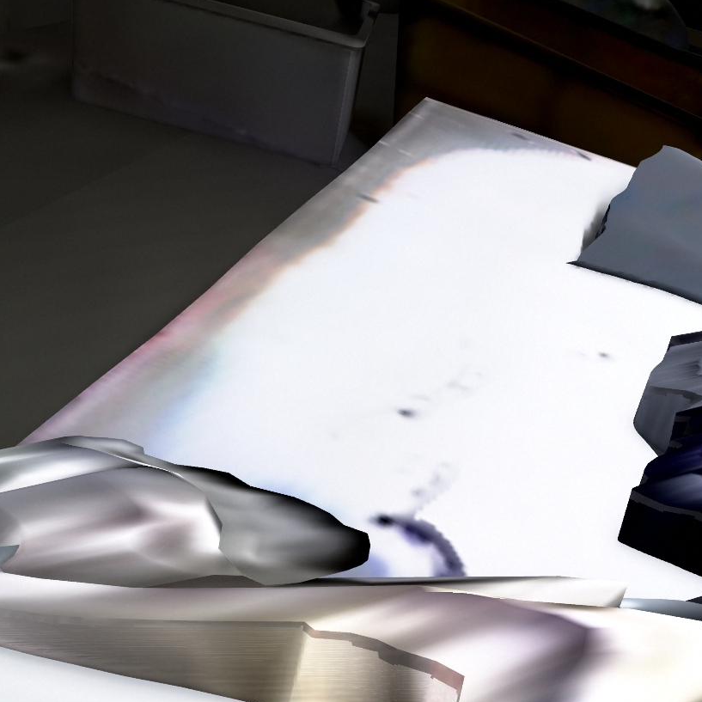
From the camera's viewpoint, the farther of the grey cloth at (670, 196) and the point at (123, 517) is the grey cloth at (670, 196).
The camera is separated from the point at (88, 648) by 403 millimeters.
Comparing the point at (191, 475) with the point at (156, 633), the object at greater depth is the point at (191, 475).
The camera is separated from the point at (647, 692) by 317 millimeters.
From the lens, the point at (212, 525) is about 424 millimeters away.
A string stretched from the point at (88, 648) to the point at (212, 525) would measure 102 millimeters.
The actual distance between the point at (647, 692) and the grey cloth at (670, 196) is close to 1000 millimeters.
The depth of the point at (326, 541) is 476 millimeters.
